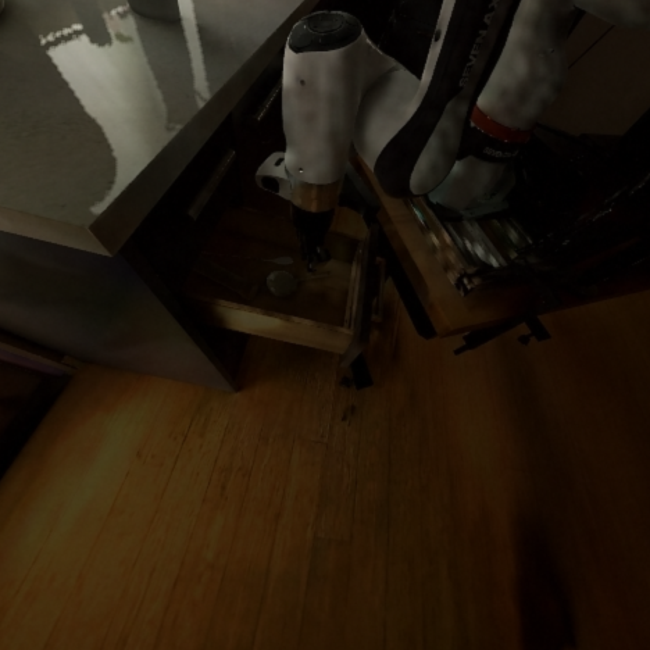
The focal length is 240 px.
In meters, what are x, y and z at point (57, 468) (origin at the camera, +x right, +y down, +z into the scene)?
(-0.908, 0.486, 0.810)

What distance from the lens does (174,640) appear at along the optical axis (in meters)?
0.699

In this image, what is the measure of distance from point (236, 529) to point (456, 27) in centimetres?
120.6

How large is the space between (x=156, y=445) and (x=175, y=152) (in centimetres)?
99.8

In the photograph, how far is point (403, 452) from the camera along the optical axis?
1.032 m

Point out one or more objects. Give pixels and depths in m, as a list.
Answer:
- small strainer (284,286): 0.540 m

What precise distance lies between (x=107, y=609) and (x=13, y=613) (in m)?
0.235

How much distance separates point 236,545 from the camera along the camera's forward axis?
810 mm

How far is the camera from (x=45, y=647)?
653 mm

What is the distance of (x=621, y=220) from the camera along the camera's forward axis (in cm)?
42.6

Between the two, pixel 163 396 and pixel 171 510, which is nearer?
pixel 171 510

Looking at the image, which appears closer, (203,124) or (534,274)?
(203,124)

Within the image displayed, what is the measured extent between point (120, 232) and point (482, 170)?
599 millimetres

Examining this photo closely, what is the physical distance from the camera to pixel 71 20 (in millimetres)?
349

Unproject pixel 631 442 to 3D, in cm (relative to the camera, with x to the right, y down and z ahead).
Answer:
(160.9, 61.5, 125.6)

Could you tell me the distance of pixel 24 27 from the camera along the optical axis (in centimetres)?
31.8

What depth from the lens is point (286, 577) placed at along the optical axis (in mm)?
798

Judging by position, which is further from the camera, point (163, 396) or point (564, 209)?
point (163, 396)
